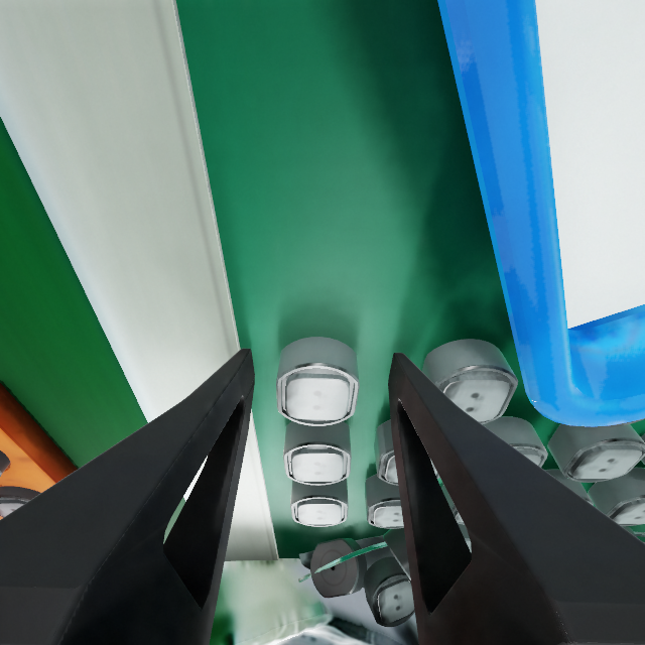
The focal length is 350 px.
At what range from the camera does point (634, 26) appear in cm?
6.0

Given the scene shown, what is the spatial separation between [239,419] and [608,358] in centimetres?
10.4

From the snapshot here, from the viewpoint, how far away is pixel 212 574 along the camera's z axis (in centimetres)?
8.2

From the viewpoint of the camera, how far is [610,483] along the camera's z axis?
0.149m

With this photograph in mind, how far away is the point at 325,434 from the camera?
0.122 m

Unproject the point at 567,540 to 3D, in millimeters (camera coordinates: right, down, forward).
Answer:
(32, 28, 45)

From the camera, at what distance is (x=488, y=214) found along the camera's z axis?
62 mm

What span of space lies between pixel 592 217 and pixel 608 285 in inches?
0.87

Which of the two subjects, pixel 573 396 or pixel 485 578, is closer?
pixel 485 578

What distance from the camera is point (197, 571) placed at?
3.24 inches

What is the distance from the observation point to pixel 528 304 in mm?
70

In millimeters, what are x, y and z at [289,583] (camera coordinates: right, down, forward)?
(-18, 141, 190)

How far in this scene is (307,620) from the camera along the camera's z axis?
0.162 m

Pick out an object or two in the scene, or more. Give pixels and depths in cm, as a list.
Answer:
- grey component [317, 364]: 9.6 cm

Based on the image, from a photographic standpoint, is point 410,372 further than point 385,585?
No

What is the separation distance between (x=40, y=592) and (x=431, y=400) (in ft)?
0.230

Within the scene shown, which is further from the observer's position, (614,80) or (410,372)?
(410,372)

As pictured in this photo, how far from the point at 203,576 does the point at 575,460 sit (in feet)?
0.410
